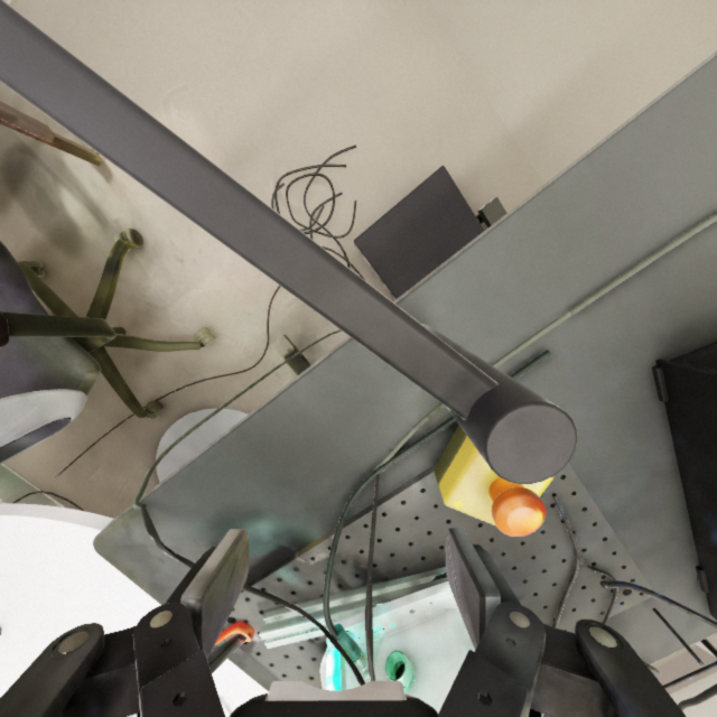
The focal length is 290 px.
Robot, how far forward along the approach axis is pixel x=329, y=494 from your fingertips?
about 7.2 in
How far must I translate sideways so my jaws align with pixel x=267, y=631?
3.9 in to the left
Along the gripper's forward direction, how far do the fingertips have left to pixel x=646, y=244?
about 5.0 in
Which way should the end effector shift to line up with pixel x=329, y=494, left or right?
left
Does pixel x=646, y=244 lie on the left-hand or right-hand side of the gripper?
right
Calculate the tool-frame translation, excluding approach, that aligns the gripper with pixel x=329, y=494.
1.1 in to the left / 3.0 in down
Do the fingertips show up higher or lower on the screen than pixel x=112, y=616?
higher
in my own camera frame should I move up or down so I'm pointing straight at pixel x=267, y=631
down
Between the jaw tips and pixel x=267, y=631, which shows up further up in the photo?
the jaw tips
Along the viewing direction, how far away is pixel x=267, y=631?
about 13.2 in
